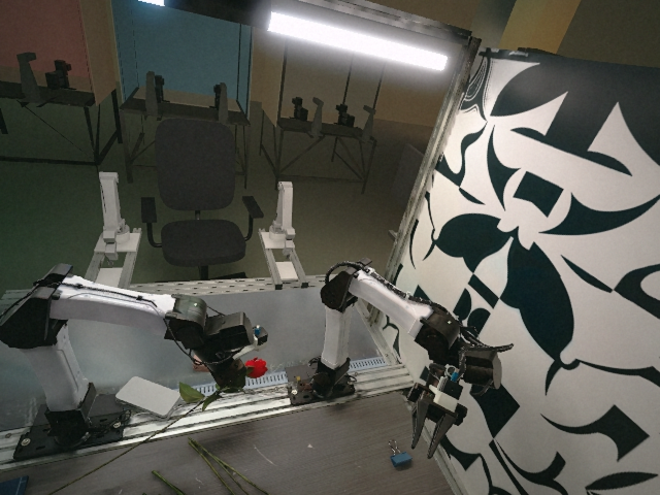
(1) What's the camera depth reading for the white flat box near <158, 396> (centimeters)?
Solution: Somewhere near 87.0 centimeters.
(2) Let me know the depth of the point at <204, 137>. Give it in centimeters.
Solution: It's roughly 202.8 centimeters from the lens.
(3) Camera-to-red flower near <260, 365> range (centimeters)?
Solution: The depth is 83.4 centimeters.
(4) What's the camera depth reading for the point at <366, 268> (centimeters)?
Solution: Somewhere near 75.1 centimeters.
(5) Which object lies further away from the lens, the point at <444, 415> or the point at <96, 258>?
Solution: The point at <96, 258>, by depth.
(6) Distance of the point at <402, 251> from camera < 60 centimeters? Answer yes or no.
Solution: no
